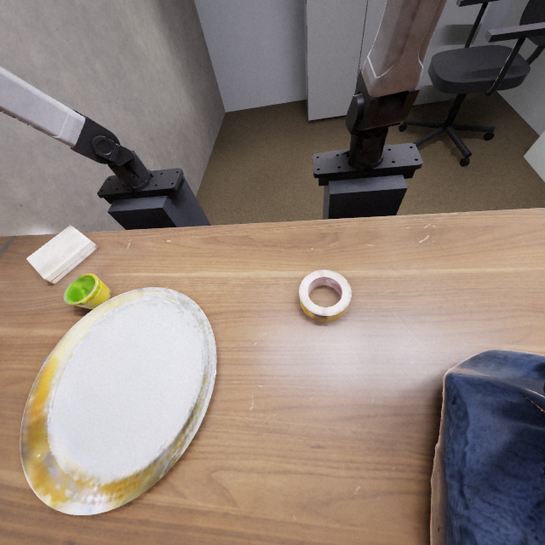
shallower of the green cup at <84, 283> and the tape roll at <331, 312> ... the tape roll
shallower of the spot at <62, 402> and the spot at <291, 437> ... the spot at <291, 437>
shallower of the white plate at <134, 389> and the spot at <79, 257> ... the white plate at <134, 389>
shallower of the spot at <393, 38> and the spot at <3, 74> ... the spot at <393, 38>
